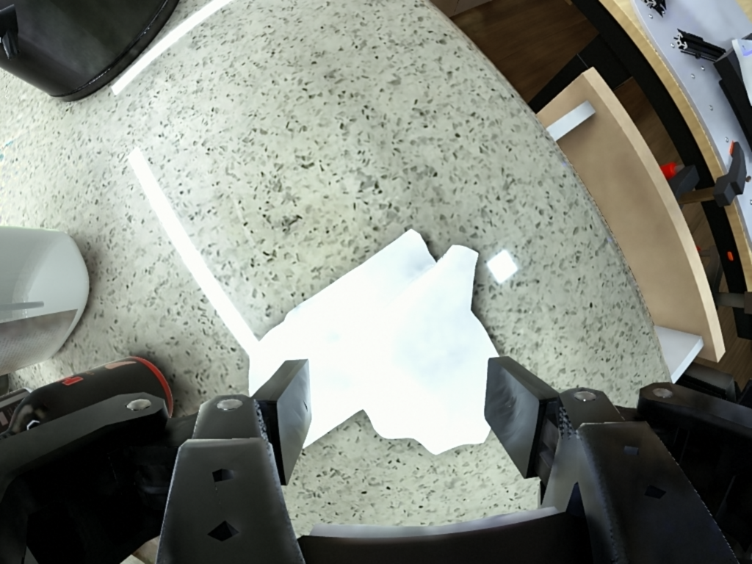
[INFO] lateral and vertical fingertip move to the spot at pixel x=356, y=328 (inches; positive means left and up): 0.7, 0.3
[INFO] finger-to-spot at pixel x=413, y=408 gap (inches): 2.5
[INFO] jaw alignment to the spot at pixel x=425, y=308 (inches; count left and up as positive): -0.6, 0.7
[INFO] the spot at pixel x=356, y=328 approach depth from the jaw tips (inches): 2.3
[INFO] the spot at pixel x=425, y=308 approach depth from the jaw tips (inches): 1.9
